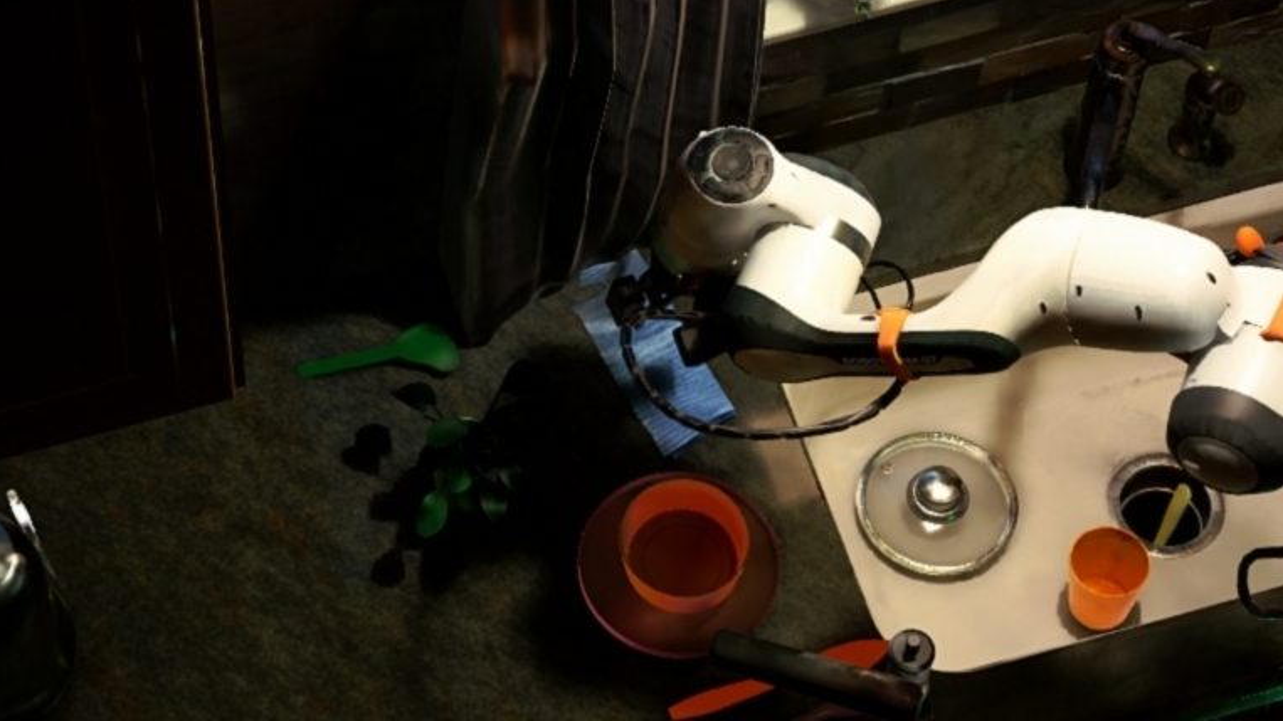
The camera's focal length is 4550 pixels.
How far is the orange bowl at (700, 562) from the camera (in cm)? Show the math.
Actual size ≈ 12.2 cm
Edges: (652, 603), (711, 484)
Apparent size = √((711 − 652)² + (603 − 484)²) = 133 px
Depth = focal length × actual size ÷ apparent size = 4550 × 12.2 ÷ 133 = 417.4 cm
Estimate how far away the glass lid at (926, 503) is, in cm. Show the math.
Actual size ≈ 15.7 cm
Edges: (856, 503), (1018, 503)
Apparent size = 1018 − 856 = 162 px
Depth = focal length × actual size ÷ apparent size = 4550 × 15.7 ÷ 162 = 441.0 cm
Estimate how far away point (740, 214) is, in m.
3.740
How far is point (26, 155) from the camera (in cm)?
322.5
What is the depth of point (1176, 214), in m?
4.332
